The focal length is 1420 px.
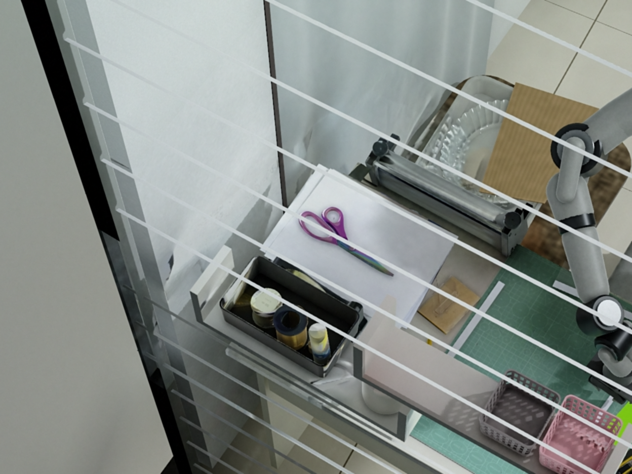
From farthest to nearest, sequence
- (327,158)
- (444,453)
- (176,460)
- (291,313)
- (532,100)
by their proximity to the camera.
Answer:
(532,100)
(176,460)
(327,158)
(444,453)
(291,313)

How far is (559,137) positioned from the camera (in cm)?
240.8

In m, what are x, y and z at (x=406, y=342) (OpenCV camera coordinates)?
(0.139, 0.163, 2.185)

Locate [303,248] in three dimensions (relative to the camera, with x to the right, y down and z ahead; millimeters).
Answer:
(-22, 20, 2587)

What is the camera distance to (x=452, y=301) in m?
2.698

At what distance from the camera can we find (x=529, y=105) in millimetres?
3450

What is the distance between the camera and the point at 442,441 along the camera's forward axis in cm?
257.0

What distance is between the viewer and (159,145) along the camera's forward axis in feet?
7.246

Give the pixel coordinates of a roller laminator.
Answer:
[455, 197]

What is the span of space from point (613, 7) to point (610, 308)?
1822 mm

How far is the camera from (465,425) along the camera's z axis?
211.8 centimetres

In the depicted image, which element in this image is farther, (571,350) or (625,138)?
(571,350)

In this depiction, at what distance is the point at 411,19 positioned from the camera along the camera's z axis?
3059mm

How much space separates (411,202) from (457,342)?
0.317 metres

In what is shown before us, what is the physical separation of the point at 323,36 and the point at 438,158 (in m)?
0.874

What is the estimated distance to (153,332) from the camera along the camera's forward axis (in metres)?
2.579

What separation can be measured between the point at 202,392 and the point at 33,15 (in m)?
1.390

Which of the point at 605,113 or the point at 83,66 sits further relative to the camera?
the point at 605,113
